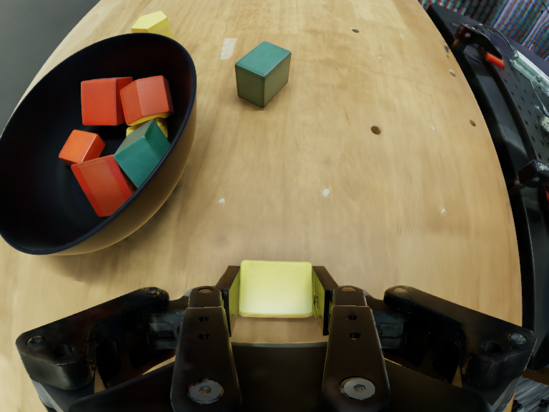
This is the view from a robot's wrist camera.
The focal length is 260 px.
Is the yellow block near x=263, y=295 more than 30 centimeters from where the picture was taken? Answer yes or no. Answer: No
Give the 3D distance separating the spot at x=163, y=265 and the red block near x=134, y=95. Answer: Approximately 11.7 centimeters
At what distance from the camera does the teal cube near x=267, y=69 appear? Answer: Approximately 17.2 centimeters
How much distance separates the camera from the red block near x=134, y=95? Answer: Approximately 15.0 centimeters
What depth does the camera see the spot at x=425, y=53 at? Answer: Approximately 25.4 centimeters
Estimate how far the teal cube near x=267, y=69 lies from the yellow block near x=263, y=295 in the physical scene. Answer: Approximately 15.1 centimeters
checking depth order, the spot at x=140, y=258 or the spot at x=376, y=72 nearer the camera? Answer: The spot at x=140, y=258
